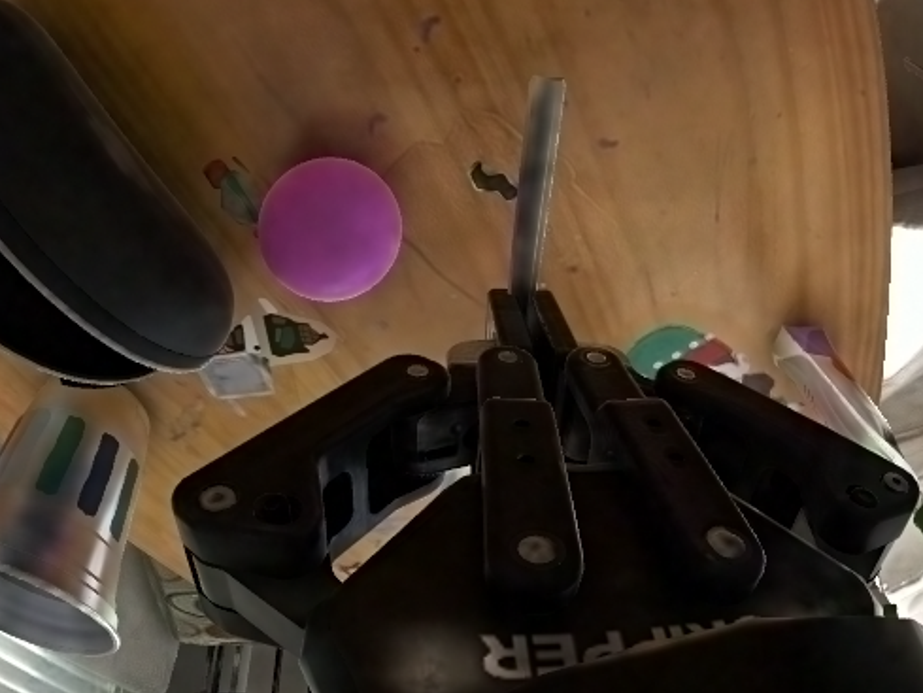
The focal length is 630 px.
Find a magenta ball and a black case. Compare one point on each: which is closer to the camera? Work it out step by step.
Magenta ball: pixel (321, 250), depth ≈ 18.8 cm
Black case: pixel (40, 202), depth ≈ 14.5 cm
Compare the depths: 14.5 < 18.8
Closer: black case
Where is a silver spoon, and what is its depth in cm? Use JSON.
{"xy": [533, 204], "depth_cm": 14.3}
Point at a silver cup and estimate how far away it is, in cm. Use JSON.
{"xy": [57, 467], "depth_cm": 24.1}
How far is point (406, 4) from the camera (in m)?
0.18
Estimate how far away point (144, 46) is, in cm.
18.4
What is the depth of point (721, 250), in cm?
24.2
